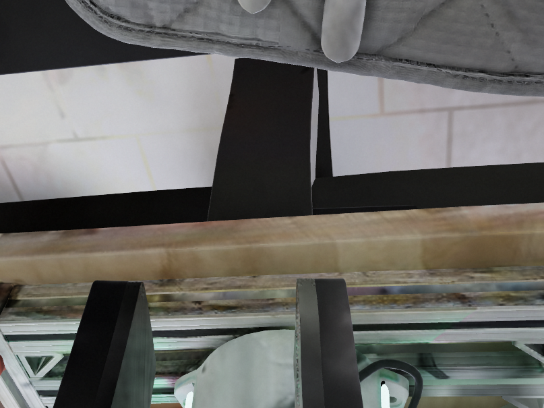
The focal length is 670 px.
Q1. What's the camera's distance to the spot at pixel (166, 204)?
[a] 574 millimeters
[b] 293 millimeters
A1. a

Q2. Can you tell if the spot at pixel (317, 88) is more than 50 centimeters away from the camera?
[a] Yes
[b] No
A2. a

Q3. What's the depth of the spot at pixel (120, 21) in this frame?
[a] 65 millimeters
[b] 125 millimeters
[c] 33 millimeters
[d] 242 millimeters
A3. d

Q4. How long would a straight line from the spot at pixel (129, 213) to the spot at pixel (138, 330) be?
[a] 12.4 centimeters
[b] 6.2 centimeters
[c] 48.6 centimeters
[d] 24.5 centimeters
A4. c

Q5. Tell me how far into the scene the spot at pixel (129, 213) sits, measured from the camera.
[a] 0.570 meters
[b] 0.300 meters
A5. a

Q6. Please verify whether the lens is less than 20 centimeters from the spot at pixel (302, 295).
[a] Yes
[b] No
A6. a

